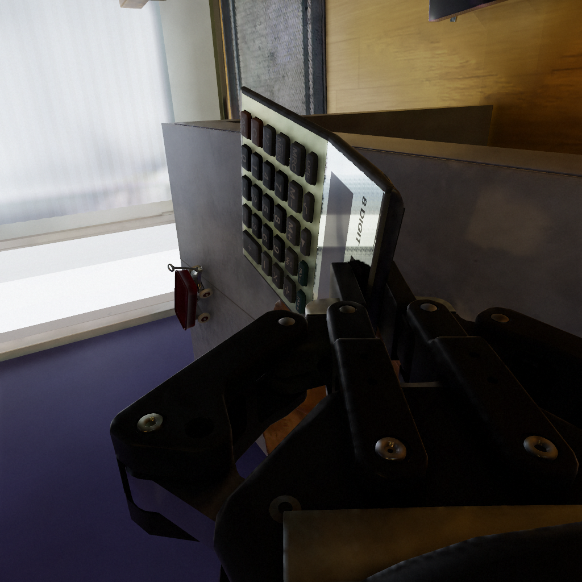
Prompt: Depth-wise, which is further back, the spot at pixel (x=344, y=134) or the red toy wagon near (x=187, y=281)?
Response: The red toy wagon near (x=187, y=281)

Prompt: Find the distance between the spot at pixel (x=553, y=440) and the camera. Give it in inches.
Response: 2.9 in

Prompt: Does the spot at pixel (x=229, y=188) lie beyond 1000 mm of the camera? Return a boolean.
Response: False

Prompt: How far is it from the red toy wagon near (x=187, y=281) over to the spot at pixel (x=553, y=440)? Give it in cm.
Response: 59.3 cm

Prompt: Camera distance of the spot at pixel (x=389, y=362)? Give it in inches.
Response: 3.8 in

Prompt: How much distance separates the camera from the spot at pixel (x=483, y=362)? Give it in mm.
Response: 95 mm

